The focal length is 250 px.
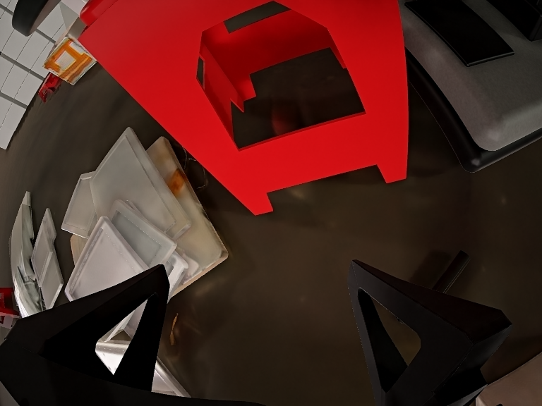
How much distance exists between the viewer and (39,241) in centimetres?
95.7

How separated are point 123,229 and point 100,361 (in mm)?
608

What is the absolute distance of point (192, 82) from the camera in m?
0.205

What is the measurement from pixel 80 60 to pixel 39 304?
1566 millimetres

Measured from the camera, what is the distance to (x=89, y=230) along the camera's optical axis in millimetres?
657

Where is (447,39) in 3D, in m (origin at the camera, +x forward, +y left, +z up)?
(0.294, -0.312, 0.291)

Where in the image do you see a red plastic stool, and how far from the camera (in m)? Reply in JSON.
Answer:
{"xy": [150, 31], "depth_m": 0.146}

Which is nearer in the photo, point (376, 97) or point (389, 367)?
point (389, 367)

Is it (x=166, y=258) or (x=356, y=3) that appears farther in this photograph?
(x=166, y=258)

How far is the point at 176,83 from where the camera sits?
0.202m

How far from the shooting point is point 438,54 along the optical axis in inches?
12.35

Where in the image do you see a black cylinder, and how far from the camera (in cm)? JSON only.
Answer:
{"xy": [445, 282], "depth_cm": 36.3}

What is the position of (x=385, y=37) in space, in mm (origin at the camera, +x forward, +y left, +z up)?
(170, -102, 147)

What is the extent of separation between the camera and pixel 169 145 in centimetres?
69.7

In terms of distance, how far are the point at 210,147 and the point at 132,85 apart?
5.16 inches

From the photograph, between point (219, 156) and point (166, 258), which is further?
point (166, 258)

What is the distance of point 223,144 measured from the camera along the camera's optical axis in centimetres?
30.2

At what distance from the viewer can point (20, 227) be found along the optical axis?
1.032m

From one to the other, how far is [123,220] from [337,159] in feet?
1.758
